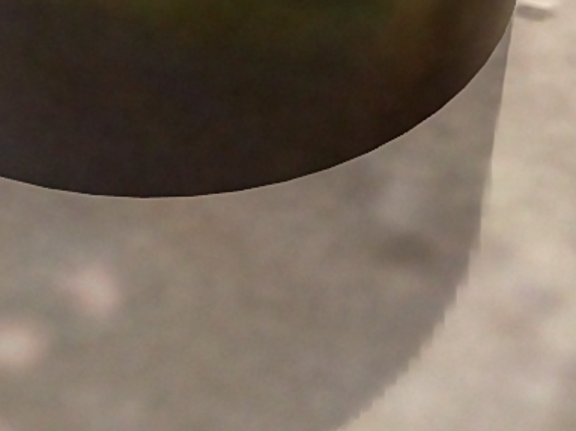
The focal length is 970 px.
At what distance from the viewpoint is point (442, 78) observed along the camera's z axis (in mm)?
136

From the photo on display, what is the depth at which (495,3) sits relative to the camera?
0.137m

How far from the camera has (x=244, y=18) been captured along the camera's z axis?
0.356 ft

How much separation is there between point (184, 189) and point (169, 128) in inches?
0.47

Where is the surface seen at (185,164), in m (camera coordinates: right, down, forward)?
(-0.013, -0.007, 0.125)

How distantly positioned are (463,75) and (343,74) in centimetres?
2.8

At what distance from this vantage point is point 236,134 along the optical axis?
0.122 meters

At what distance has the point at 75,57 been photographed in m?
0.111

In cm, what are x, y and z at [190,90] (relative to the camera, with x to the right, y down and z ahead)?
(-1.2, -1.5, 11.5)

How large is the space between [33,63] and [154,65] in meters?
0.014

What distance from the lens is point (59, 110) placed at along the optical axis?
11.8 cm

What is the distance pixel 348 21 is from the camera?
114 millimetres

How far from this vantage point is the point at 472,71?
0.144m

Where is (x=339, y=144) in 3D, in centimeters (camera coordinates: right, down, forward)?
(0.7, -0.9, 13.1)

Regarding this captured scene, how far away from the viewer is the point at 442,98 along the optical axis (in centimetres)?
14.0
